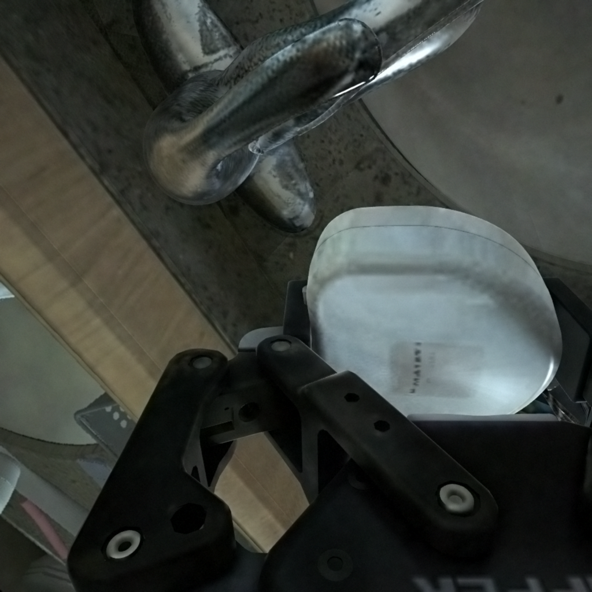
[INFO] nearest pick (the tap at x=218, y=154, pixel x=125, y=42): The tap at x=218, y=154
[INFO] Distance (pixel x=14, y=131, the tap at x=218, y=154): 91 millimeters
[INFO] pixel x=70, y=62 → pixel x=125, y=42 length: 45 millimeters
